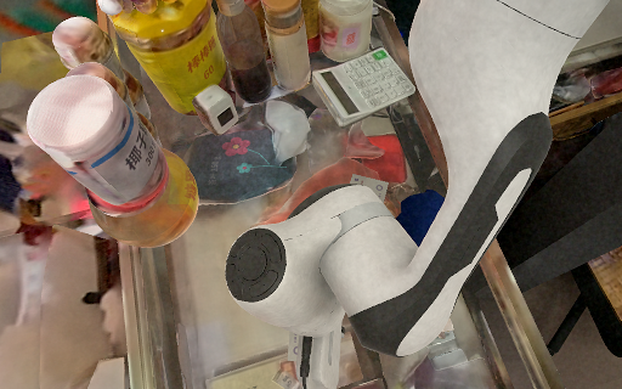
In this photo, of the white calculator located at x=386, y=83 and the dark drink bottle located at x=250, y=52, the more distant one is the white calculator.
In this photo, of pixel x=244, y=238 and pixel x=126, y=264, the more distant one is pixel x=126, y=264.
In this photo, of the white sugar jar located at x=334, y=30 and pixel x=527, y=323, the more distant one is the white sugar jar located at x=334, y=30.
In this photo, of pixel x=601, y=331 and pixel x=7, y=197, the more distant one is pixel x=601, y=331.
In this photo, of pixel x=572, y=283 and pixel x=273, y=321, the more distant one is pixel x=572, y=283.
A string stretched from the white sugar jar located at x=334, y=30 to the dark drink bottle located at x=250, y=52 would measure 17 cm.
From the white calculator located at x=386, y=83 to pixel x=527, y=323 it is 47 cm.
